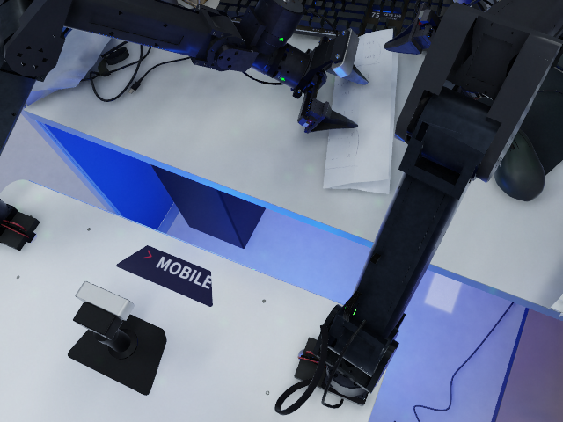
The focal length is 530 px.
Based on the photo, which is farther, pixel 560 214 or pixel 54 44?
pixel 560 214

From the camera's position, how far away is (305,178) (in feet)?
2.77

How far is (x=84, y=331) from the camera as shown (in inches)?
29.82

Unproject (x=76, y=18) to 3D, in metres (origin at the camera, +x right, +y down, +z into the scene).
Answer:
(-0.237, -0.222, 0.606)

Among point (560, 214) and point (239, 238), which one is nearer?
point (560, 214)

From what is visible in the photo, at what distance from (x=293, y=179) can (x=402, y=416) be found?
82.2 centimetres

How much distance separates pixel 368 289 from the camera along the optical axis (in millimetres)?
531

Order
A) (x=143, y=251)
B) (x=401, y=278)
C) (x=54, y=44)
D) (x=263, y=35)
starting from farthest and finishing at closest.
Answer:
1. (x=143, y=251)
2. (x=263, y=35)
3. (x=54, y=44)
4. (x=401, y=278)

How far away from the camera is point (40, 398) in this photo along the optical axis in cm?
71.8

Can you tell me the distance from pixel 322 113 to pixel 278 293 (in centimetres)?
26.9

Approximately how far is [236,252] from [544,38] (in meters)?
1.30

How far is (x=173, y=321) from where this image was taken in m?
0.75

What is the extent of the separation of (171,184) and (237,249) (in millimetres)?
340

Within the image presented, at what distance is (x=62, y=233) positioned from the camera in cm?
84.1

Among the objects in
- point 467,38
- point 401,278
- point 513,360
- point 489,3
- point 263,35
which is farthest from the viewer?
point 513,360

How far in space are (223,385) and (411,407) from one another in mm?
825

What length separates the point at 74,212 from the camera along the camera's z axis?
858 millimetres

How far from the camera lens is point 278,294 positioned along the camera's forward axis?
2.475 ft

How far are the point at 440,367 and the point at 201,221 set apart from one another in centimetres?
77.5

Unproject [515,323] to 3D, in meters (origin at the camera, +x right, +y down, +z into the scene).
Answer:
(0.633, 0.306, 1.425)

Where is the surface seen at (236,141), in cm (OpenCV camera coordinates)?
(-7.7, -11.9, 89.2)

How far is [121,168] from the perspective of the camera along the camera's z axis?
1322 mm

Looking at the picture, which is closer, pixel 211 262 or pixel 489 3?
pixel 211 262
